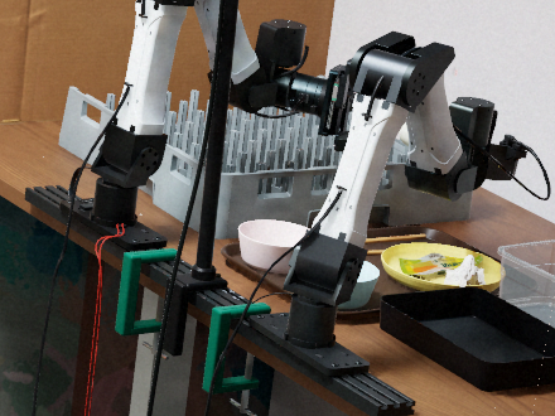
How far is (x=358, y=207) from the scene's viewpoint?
382.6 centimetres

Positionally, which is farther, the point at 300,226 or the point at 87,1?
the point at 87,1

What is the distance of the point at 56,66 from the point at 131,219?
63.3 cm

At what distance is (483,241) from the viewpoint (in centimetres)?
448.6

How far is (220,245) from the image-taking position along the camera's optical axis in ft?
14.12

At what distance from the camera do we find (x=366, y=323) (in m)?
4.05

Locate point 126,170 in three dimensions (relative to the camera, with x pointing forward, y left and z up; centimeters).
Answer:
(420.9, 21.9, 5.4)

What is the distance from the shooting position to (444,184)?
4019 millimetres

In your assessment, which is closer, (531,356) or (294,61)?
(531,356)

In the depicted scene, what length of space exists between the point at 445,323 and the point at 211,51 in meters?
0.55

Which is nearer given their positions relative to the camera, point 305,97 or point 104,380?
point 305,97

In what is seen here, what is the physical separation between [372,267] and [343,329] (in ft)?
0.49

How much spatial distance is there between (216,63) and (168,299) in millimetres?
333

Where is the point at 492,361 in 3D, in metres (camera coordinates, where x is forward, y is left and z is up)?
(3.960, -0.294, -0.209)

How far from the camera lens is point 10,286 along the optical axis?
4934 mm

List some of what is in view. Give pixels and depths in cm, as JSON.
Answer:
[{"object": "black bin", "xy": [512, 339], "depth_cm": 405.3}]

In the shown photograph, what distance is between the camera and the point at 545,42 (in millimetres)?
4610

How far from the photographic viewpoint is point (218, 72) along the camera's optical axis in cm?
395.0
